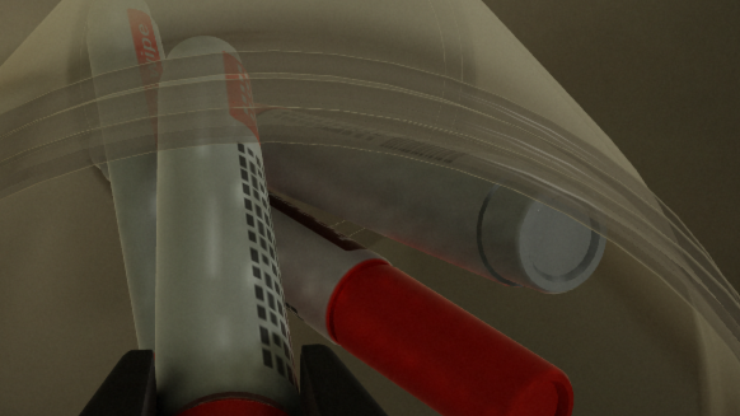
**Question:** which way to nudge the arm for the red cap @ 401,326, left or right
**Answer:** right

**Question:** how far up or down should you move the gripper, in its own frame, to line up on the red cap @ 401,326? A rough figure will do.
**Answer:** down 2 cm

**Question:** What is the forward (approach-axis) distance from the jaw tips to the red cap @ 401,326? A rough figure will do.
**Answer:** 4 cm

